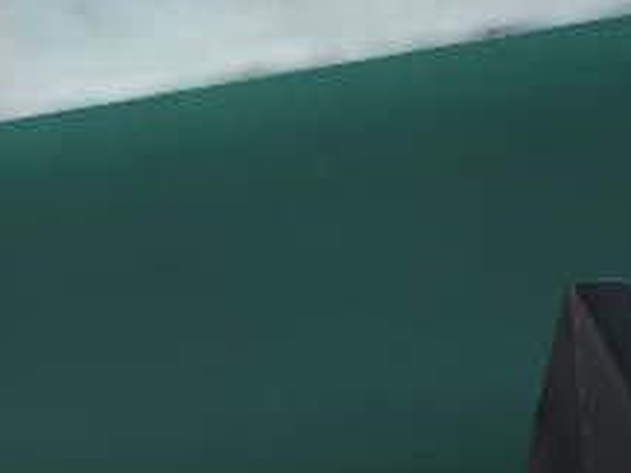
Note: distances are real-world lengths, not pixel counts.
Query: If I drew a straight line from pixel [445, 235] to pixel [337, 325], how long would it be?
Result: 2.8 cm
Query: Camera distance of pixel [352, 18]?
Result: 25.1 cm
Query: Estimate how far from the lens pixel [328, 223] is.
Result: 31.1 cm
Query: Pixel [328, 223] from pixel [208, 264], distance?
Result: 2.2 cm
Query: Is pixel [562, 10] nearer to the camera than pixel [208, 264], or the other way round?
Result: Pixel [562, 10]
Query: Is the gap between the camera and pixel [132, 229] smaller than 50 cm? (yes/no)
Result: Yes
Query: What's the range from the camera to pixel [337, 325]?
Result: 32.8 cm
